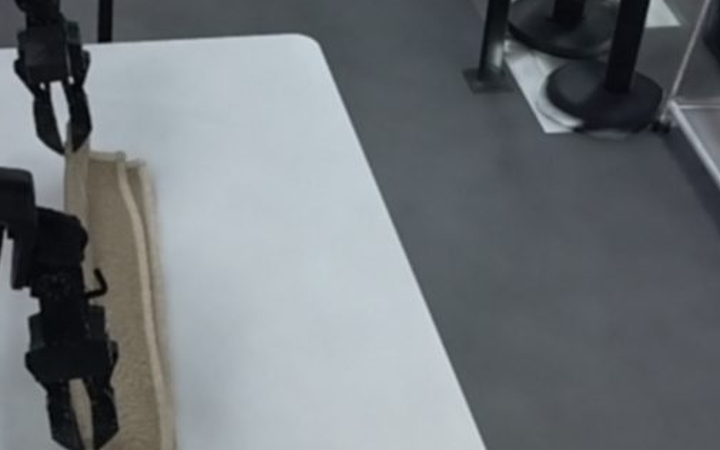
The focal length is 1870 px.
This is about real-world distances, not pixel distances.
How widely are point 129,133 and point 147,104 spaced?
0.255 feet

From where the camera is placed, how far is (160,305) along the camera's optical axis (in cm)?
228.7

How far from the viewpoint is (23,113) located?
2.61 m

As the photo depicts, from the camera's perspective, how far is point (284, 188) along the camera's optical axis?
8.259 feet

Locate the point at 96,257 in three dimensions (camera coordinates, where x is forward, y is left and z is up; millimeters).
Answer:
(2337, 330, -40)

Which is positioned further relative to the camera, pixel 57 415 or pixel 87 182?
pixel 87 182

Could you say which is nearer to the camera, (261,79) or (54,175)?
(54,175)

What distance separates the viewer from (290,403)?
217.2 centimetres

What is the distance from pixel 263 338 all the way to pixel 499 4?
6.794 feet

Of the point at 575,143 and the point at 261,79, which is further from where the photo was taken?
the point at 575,143

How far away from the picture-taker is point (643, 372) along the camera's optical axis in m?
3.53

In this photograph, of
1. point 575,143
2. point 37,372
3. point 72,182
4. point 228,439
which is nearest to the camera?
point 37,372

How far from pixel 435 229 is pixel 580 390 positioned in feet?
1.77

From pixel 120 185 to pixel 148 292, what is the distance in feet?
0.74

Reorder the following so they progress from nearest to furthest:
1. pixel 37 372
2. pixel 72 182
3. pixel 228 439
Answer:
pixel 37 372 < pixel 228 439 < pixel 72 182

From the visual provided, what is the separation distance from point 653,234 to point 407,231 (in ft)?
1.71

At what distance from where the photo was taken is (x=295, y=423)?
7.039 feet

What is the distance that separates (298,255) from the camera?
2.40 m

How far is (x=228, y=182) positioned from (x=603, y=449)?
44.27 inches

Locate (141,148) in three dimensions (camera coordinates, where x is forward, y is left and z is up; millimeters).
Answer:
(2566, 300, 105)

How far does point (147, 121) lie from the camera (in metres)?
2.62

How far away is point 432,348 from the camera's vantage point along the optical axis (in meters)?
2.27

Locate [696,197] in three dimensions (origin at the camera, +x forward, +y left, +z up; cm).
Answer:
(402.9, -72.5, 6.0)
